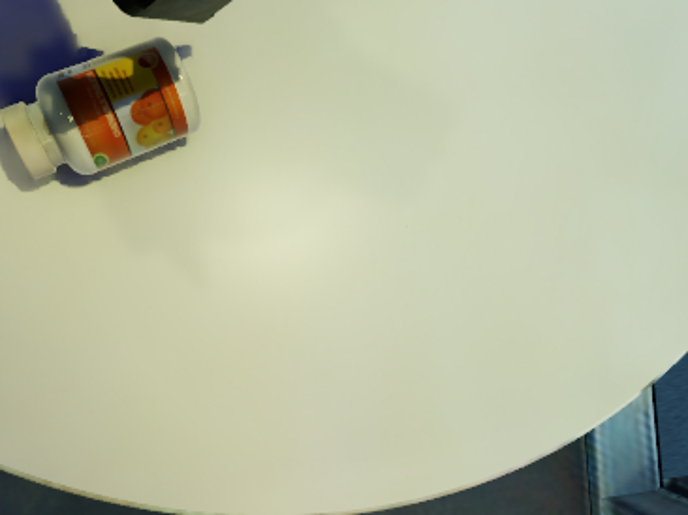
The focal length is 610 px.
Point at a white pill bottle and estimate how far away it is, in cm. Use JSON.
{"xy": [87, 108], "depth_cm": 30.7}
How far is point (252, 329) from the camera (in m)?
0.373
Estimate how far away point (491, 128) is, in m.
0.426
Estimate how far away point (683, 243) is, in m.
0.457
